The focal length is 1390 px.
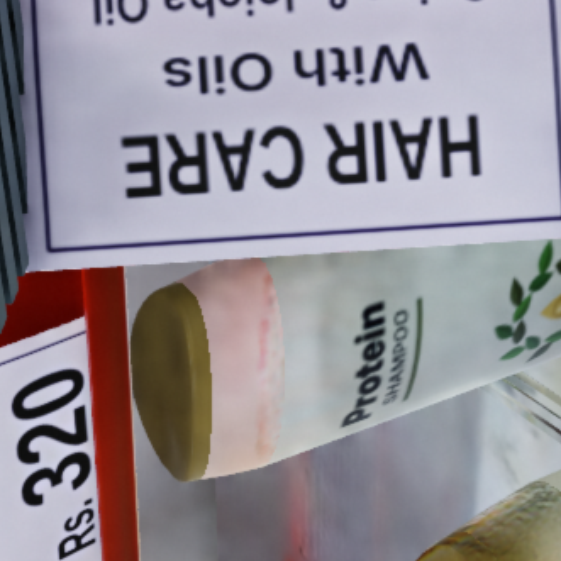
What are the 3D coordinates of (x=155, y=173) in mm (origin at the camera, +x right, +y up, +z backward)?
(-9, 8, -101)

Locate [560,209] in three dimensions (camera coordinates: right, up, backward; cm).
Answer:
(2.0, 0.5, -9.9)

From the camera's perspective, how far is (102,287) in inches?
6.36

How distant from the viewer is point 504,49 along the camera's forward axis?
0.328 feet

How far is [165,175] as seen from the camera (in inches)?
3.97

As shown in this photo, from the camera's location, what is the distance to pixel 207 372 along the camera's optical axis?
340mm

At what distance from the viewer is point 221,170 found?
101 mm

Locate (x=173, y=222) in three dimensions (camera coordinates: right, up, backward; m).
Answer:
(-0.008, 0.004, -0.101)

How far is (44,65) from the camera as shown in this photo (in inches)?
4.01

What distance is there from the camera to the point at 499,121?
100 mm

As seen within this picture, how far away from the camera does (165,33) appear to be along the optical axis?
101 mm

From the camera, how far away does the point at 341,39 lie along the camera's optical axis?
101mm

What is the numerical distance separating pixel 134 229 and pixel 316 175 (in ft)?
0.045

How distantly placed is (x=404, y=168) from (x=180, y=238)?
1.7 centimetres
